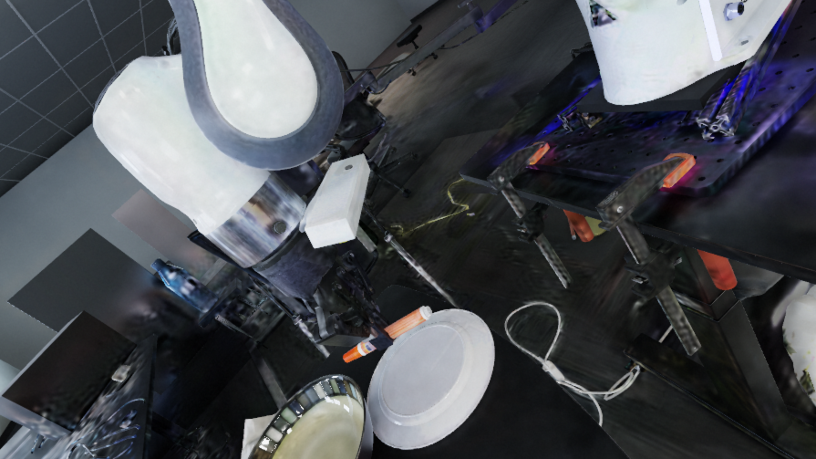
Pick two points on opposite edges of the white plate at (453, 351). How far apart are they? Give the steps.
Real span ≈ 18.7 cm
Opposite edges: (375, 434), (485, 323)
Span in pixels = √((485 - 375)² + (434 - 323)²) = 156 px
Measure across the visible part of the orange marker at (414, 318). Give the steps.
Real span ≈ 5.7 cm
Opposite edges: (389, 333), (431, 309)
Span in pixels = √((431 - 389)² + (333 - 309)²) = 48 px
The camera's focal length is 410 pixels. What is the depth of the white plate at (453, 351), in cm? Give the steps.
Distance from the camera = focal length · real span / span in pixels = 410 · 18.7 / 156 = 49.1 cm
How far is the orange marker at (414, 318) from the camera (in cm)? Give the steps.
Distance from the camera = focal length · real span / span in pixels = 410 · 5.7 / 48 = 48.7 cm
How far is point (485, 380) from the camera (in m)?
0.448
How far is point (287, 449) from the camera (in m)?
0.540
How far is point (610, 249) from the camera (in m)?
1.418
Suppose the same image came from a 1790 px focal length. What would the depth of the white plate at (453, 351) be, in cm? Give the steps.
Distance from the camera = focal length · real span / span in pixels = 1790 · 18.7 / 156 = 214.6 cm
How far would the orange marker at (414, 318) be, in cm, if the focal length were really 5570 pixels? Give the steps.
Distance from the camera = focal length · real span / span in pixels = 5570 · 5.7 / 48 = 661.4 cm
